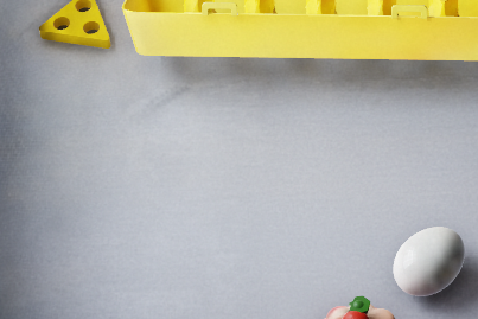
**Question:** Set the gripper width for the loose white egg at (419, 266): how wide is it (meters)? Format: JSON
**Answer:** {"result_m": 0.05}

**Question:** How far is it from the yellow egg carton at (308, 4) over to the loose white egg at (419, 266) (meters)? Format: JSON
**Answer:** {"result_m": 0.23}

